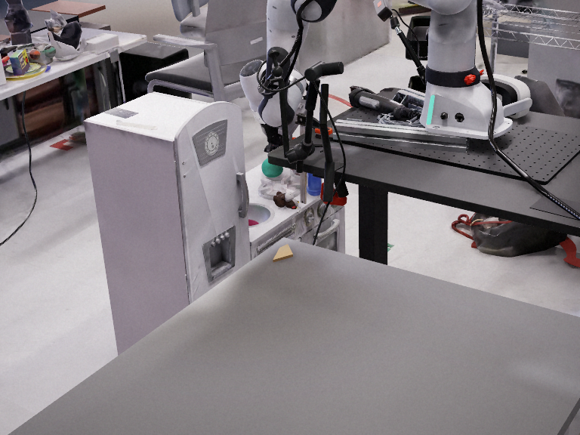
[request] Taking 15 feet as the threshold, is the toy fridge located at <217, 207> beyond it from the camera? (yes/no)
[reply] No.
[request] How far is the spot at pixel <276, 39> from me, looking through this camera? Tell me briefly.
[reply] That's 7.8 feet.
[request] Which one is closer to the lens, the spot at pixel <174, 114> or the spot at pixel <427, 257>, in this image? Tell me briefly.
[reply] The spot at pixel <174, 114> is closer.
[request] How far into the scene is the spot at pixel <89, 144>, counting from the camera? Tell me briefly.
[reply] That's 7.8 feet.
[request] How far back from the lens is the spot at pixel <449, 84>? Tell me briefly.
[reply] I'd say 7.2 feet.
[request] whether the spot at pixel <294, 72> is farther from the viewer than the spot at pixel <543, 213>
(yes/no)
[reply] Yes.
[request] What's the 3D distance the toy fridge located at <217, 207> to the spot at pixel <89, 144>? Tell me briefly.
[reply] approx 1.2 feet
